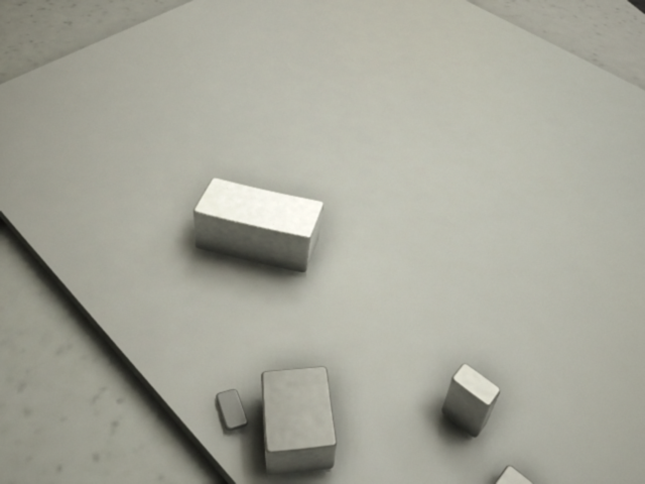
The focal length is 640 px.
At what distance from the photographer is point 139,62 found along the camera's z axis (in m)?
0.327

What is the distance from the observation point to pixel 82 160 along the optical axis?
0.273 metres

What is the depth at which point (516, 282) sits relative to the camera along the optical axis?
0.247 metres

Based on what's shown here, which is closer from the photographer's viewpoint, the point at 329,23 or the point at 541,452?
the point at 541,452

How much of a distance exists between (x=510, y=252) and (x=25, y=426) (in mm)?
187

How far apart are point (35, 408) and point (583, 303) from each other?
0.198m

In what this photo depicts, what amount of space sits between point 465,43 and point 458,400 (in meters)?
0.238

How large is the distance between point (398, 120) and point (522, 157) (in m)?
0.061

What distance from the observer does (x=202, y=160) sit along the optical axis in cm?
28.0

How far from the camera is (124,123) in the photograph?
0.960 feet

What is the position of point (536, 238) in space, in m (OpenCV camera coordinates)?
(0.089, -0.001, 0.264)

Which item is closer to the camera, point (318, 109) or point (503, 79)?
point (318, 109)

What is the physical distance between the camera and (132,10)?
377 millimetres

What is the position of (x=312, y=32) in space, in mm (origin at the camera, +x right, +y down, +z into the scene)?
(-5, -118, 360)

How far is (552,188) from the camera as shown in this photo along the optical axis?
0.287 m

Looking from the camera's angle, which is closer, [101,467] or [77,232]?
[101,467]

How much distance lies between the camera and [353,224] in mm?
261
